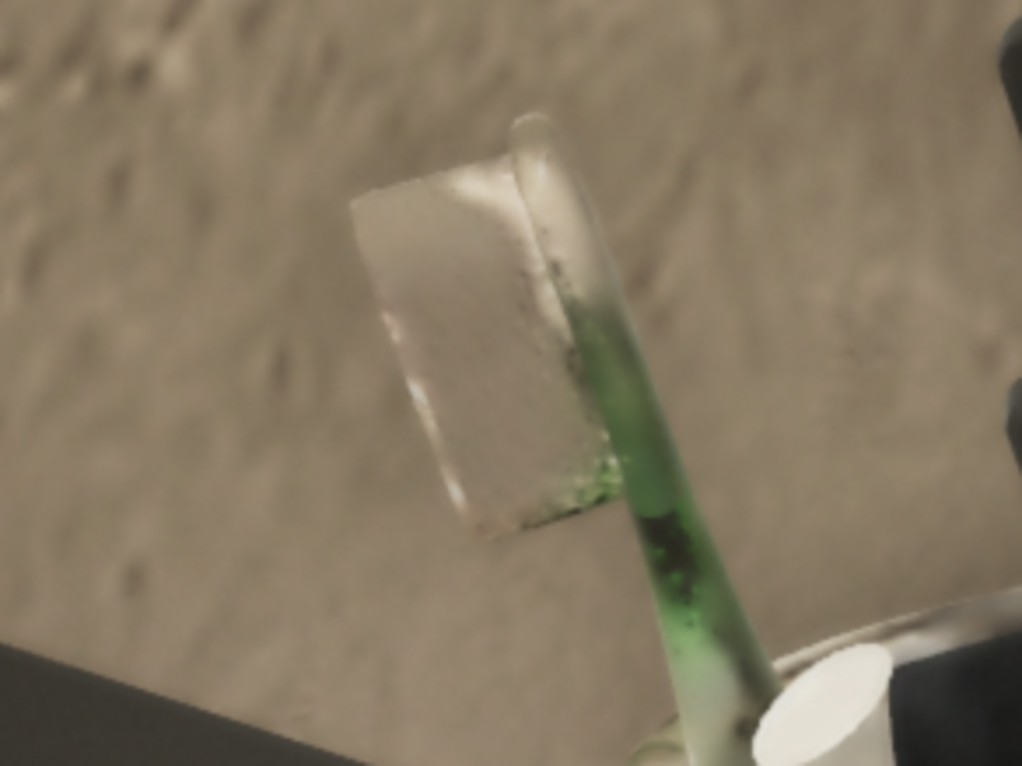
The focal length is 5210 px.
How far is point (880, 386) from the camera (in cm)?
41.0
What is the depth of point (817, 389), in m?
0.41
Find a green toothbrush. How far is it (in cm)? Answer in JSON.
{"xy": [509, 271], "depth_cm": 33.3}
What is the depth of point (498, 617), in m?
0.40
